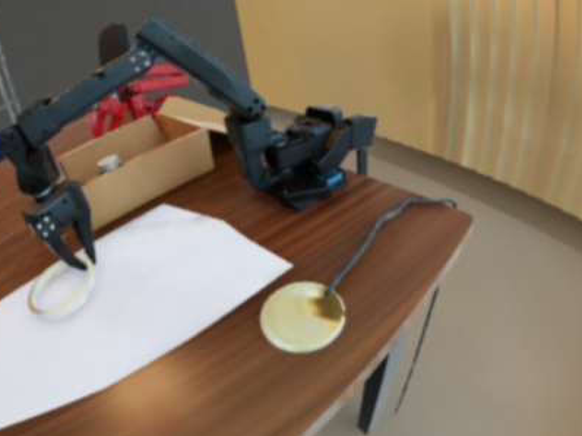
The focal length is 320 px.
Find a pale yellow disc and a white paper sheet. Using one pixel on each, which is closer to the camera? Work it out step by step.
Pale yellow disc: pixel (296, 331), depth ≈ 22.7 cm
White paper sheet: pixel (165, 300), depth ≈ 27.3 cm
Depths: 22.7 < 27.3
Answer: pale yellow disc
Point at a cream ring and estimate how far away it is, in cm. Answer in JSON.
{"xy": [46, 316], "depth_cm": 25.5}
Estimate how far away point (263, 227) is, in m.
0.34
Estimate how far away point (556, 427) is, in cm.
58.2
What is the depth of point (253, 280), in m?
0.28
